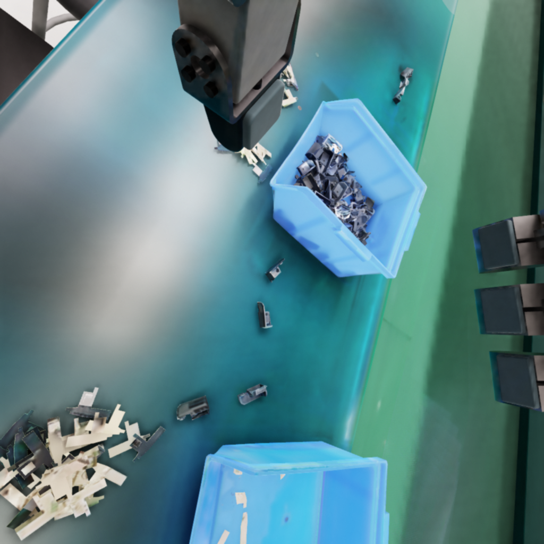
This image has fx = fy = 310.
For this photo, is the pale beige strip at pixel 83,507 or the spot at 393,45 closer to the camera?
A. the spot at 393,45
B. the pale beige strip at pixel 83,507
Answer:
B
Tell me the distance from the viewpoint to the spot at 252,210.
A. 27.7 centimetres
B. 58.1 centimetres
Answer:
A
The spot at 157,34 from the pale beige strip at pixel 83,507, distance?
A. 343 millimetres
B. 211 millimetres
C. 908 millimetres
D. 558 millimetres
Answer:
A
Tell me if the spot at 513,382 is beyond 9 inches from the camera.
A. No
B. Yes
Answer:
A
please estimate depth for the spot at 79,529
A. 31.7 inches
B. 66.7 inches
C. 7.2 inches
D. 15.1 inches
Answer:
C
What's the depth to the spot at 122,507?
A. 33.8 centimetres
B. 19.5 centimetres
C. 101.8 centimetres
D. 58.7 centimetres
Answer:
B
